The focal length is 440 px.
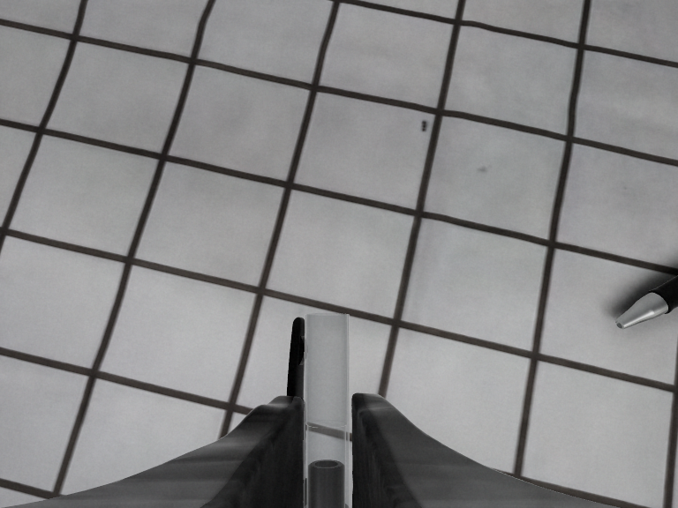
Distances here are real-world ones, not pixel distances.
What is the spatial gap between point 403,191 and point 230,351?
0.081 m

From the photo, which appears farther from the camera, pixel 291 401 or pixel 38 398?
pixel 38 398

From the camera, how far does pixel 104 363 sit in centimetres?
14.7

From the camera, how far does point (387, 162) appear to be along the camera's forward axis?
0.519 feet

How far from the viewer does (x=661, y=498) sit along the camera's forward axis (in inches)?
5.44

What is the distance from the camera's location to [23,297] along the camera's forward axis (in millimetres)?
151

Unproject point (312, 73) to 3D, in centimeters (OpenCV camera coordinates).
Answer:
(-1.0, -6.7, 16.4)

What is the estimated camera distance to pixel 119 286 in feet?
0.497

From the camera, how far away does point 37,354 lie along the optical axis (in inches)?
5.77

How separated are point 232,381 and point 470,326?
8.1 cm

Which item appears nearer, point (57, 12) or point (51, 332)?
point (51, 332)

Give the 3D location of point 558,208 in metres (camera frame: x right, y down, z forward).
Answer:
(0.077, -0.016, 0.154)

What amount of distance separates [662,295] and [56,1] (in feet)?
0.789

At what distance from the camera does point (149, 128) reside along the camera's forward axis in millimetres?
161

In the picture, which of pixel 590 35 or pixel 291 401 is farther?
pixel 590 35

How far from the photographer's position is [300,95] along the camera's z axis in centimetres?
16.3

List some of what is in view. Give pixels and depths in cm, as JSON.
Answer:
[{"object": "black pen", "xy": [645, 307], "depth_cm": 14.0}, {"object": "clear pen cap", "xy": [330, 378], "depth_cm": 9.0}]

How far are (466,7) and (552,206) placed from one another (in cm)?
8.3
